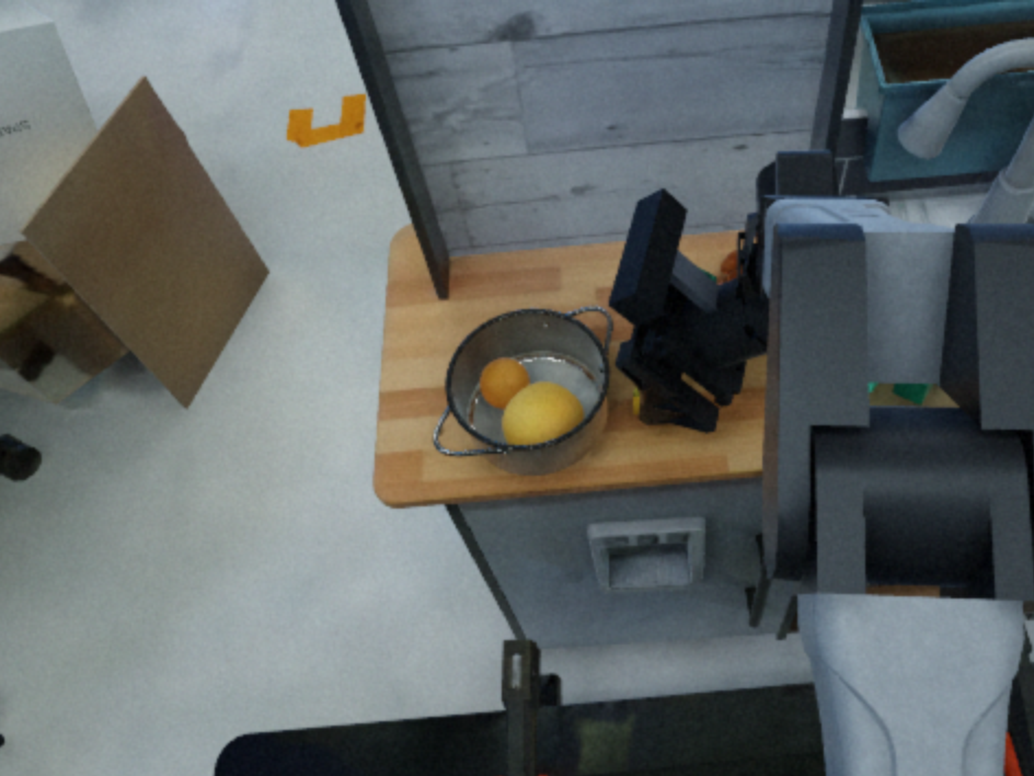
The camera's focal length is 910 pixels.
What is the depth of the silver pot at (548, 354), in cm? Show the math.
Physical size ≈ 13.5 cm
Edges: (516, 473), (527, 309)
Size in the image = √((527 - 516)² + (473 - 309)²) = 164 px
Distance from the camera = focal length · physical size / size in the image = 910 · 13.5 / 164 = 74.9 cm
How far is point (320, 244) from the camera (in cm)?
164.4
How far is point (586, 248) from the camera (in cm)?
85.7
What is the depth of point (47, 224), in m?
1.146
